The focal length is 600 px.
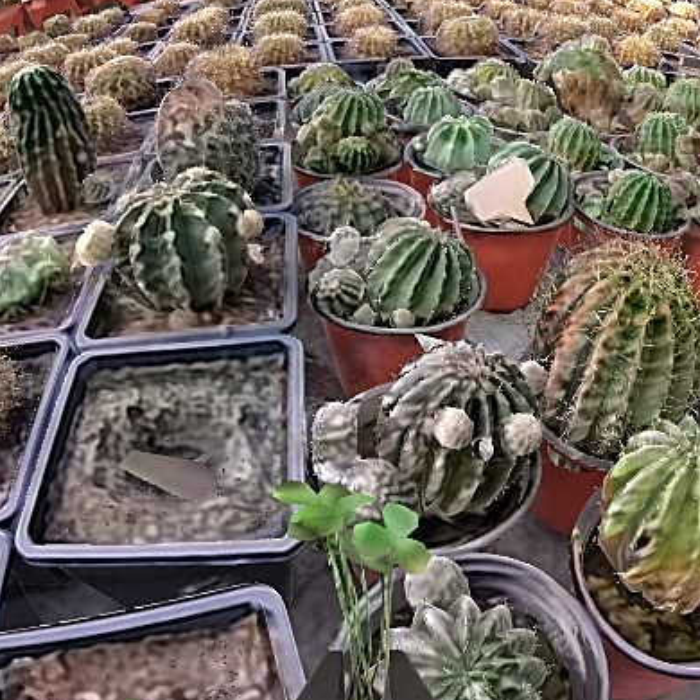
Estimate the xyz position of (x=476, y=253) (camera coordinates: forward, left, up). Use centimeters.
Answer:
(47.5, -10.2, 7.8)

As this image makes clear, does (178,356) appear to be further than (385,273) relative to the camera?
No

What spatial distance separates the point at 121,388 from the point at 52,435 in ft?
0.182

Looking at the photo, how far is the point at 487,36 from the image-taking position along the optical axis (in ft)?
2.605

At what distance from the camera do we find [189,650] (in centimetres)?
21.9

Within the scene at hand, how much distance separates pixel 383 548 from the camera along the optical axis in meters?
0.085

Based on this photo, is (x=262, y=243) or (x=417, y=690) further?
(x=262, y=243)

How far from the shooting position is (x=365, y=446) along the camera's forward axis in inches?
12.50

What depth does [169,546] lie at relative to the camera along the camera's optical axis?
241 mm

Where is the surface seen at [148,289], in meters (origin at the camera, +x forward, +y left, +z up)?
(0.346, 0.121, 0.037)

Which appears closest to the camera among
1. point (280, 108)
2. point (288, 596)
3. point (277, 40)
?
point (288, 596)

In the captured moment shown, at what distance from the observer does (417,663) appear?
179mm

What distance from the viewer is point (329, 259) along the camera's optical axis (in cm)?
42.1

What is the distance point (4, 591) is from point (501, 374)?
246 millimetres

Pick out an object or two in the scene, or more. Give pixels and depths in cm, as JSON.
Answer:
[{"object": "potted cactus", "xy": [677, 516], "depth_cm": 20.4}, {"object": "clover weed", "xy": [413, 555], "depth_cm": 8.6}]

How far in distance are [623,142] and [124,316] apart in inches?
21.76

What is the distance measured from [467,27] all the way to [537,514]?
2.371 ft

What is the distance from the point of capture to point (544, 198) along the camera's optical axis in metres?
0.452
